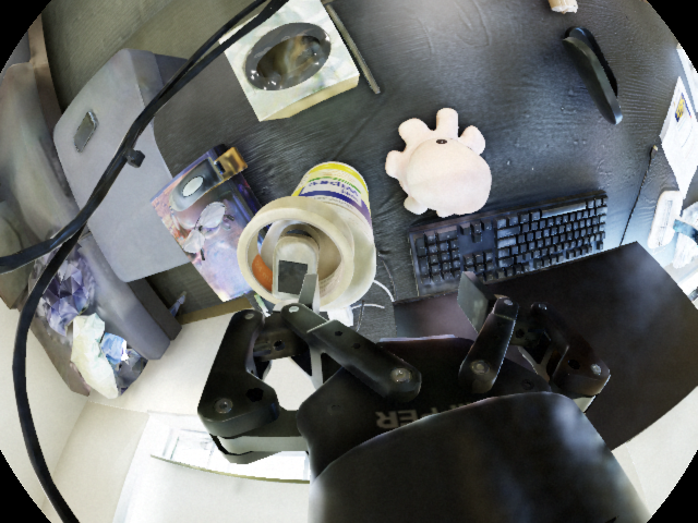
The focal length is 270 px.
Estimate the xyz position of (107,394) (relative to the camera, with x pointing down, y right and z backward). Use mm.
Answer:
(739, -1336, -958)

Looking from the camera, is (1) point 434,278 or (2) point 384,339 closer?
(2) point 384,339

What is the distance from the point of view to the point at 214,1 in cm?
67.0

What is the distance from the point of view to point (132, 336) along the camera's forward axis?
105.1 cm

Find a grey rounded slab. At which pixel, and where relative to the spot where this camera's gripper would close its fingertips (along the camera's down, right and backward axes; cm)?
(87,122), offset (-49.3, -93.1, -37.3)

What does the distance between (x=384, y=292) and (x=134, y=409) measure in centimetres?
145.7

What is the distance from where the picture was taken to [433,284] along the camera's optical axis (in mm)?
476

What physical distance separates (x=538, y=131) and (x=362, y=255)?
38.6 centimetres

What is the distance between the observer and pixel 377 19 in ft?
0.899

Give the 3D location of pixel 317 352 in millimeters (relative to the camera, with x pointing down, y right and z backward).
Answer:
(32, -11, -93)

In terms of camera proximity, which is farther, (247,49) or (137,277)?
(137,277)

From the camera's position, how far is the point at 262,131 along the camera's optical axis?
368 millimetres

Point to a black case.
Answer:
(599,84)

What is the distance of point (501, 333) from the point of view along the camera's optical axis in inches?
3.38

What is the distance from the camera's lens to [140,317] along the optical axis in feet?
3.635

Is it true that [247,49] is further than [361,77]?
No

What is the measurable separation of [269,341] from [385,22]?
1.356ft

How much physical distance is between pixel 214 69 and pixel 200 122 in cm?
9.0

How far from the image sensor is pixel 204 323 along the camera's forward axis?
1438 millimetres

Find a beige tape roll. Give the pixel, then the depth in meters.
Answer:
(292, 210), 0.188 meters
